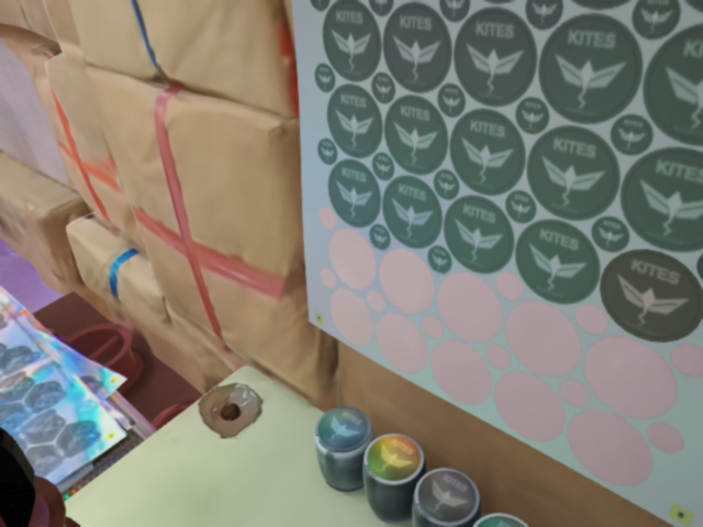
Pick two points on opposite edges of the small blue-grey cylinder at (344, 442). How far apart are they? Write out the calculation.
Real span ≈ 8.4 cm
Endpoints: (344, 406), (344, 491)
Span in the image = 491 - 406 = 85 px
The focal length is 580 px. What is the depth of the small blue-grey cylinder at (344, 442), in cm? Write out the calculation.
Distance = focal length * real span / span in the image = 580 * 8.4 / 85 = 57.3 cm
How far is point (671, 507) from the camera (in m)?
0.33
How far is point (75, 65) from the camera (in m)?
0.71
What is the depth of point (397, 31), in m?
0.34
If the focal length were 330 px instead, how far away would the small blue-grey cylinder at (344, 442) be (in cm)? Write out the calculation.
Distance = focal length * real span / span in the image = 330 * 8.4 / 85 = 32.6 cm
